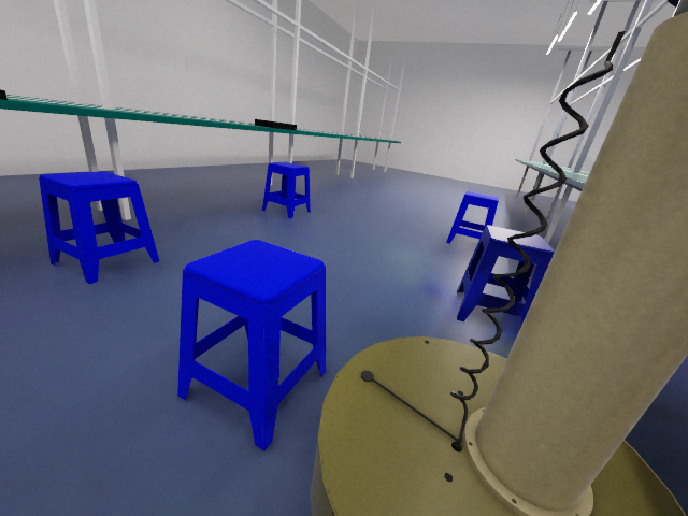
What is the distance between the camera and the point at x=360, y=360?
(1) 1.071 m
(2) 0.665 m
2
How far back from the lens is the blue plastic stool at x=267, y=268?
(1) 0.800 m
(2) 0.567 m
1
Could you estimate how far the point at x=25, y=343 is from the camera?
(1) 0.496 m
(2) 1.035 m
2
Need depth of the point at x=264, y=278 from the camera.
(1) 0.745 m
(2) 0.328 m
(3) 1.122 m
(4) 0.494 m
1
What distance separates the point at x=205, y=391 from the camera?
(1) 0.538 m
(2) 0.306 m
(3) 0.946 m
3
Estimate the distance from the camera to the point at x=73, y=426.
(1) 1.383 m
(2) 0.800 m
2
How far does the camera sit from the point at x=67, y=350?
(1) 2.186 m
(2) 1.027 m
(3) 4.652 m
2
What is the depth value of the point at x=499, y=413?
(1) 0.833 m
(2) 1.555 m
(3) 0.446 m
3
